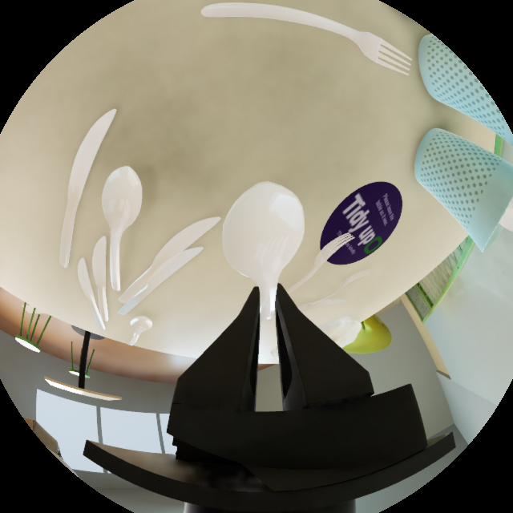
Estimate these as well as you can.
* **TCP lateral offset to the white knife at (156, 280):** Left 11 cm.
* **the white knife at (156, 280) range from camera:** 18 cm.
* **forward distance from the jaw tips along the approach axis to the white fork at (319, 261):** 9 cm.
